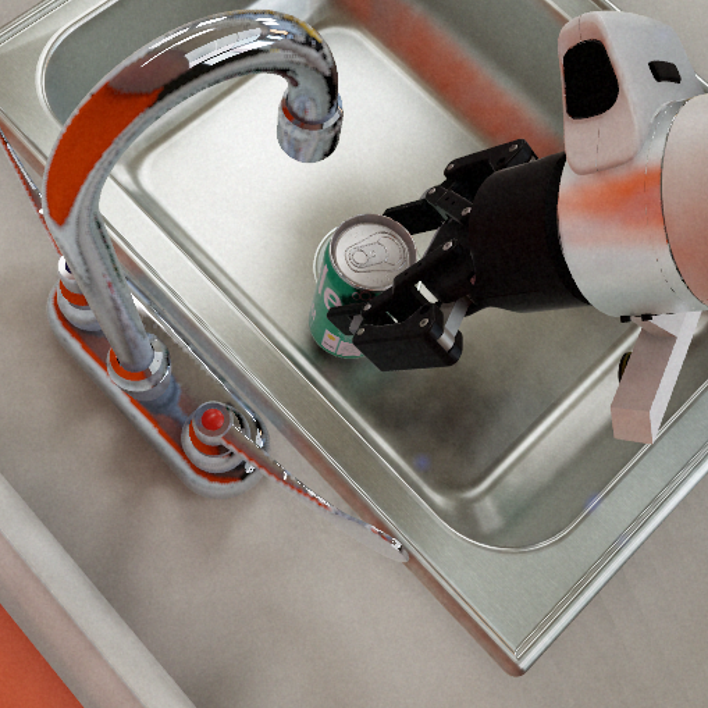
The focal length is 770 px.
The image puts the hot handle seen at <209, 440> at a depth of 0.35 m.
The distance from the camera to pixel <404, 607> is 0.40 m.
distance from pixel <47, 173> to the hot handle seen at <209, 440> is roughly 0.16 m
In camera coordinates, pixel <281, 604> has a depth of 0.39 m.
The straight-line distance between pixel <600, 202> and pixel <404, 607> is 0.22 m.
